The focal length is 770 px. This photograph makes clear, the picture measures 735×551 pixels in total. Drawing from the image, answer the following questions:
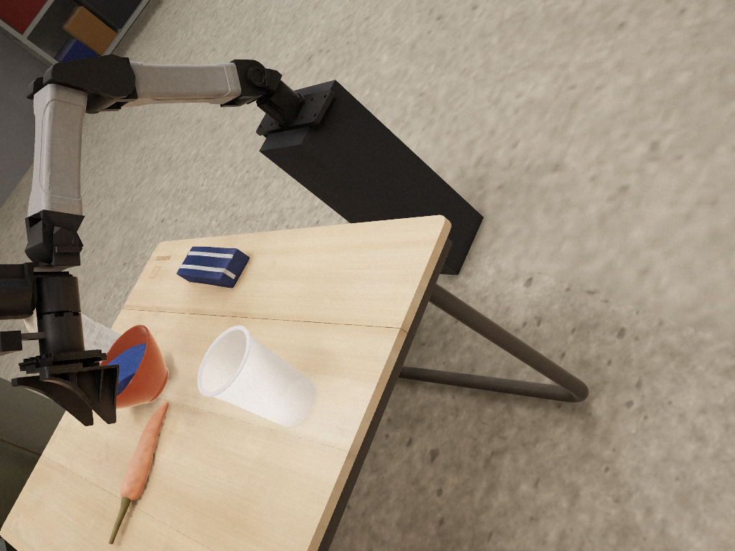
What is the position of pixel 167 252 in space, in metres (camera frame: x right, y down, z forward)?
(-0.383, -0.043, 1.484)

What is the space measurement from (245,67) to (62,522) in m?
0.79

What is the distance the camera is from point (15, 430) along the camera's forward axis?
1820 millimetres

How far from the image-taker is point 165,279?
1.43 metres

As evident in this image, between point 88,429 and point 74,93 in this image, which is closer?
point 74,93

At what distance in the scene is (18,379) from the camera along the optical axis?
1.04 meters

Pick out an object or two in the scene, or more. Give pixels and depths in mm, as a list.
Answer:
- white tub [256,383]: 866 mm
- orange vegetable [128,488]: 1078 mm

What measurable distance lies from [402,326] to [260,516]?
272mm

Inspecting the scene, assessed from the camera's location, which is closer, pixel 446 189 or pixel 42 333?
pixel 42 333

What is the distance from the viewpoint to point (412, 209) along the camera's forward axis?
4.904 ft

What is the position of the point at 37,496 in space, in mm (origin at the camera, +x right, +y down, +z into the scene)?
(-564, 378, 1324)

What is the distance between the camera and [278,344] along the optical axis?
1047mm

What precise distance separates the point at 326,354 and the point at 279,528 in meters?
0.22

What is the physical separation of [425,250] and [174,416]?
1.562ft

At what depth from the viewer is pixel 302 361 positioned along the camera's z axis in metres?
0.99

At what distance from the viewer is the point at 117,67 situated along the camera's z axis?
111.7 cm

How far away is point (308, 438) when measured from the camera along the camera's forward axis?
0.90 m

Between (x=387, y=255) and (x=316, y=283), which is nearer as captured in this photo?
(x=387, y=255)
